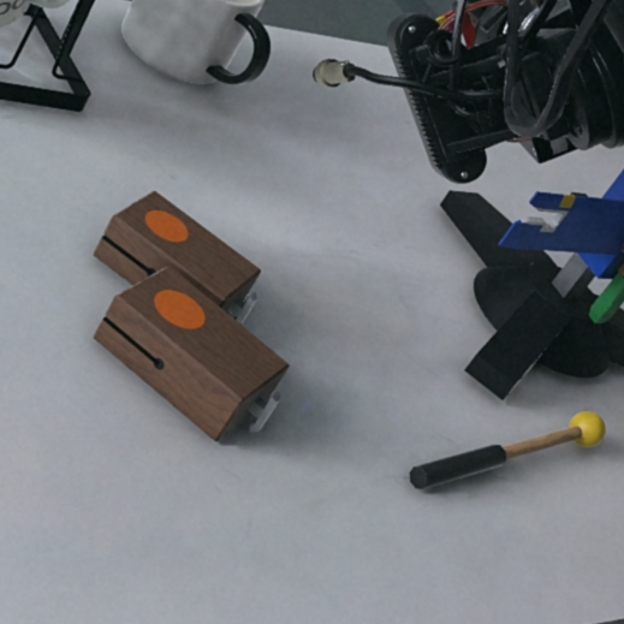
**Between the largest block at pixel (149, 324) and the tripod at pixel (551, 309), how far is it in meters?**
About 0.345 metres.

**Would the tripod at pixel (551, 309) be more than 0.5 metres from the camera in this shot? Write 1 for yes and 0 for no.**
1

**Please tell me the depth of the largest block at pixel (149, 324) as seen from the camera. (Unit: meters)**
About 0.782 metres.

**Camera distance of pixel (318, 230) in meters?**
About 1.013 metres.

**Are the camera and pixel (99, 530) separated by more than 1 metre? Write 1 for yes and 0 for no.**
0

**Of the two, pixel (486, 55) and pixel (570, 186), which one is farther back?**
Pixel (570, 186).

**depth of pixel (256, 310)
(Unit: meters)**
About 0.903 metres.

